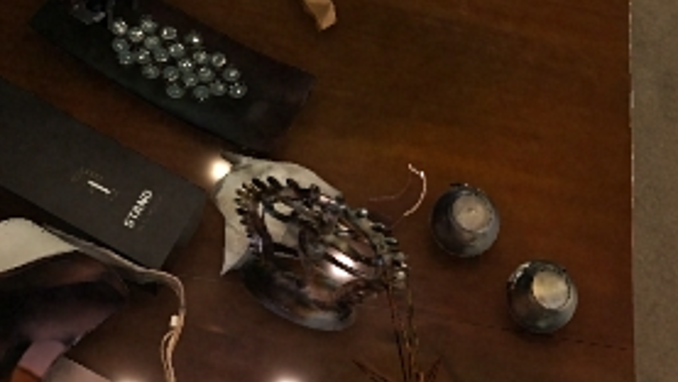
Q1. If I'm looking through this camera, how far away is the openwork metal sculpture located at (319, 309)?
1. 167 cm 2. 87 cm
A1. 2. 87 cm

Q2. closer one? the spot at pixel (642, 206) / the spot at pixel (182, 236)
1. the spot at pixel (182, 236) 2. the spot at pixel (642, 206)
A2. 1. the spot at pixel (182, 236)

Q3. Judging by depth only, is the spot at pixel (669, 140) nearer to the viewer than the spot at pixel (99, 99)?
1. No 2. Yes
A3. 1. No

